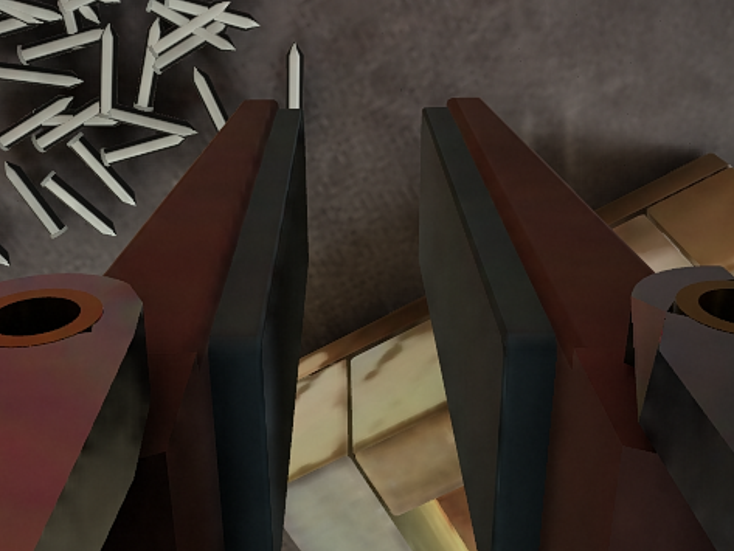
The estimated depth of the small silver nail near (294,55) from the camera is 13.7 cm.
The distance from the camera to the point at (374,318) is 15.8 cm.
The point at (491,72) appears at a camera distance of 14.2 cm.
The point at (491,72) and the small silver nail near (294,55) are 3.1 cm apart.
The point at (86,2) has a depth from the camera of 13.2 cm.
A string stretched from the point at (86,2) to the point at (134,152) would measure 2.3 cm.
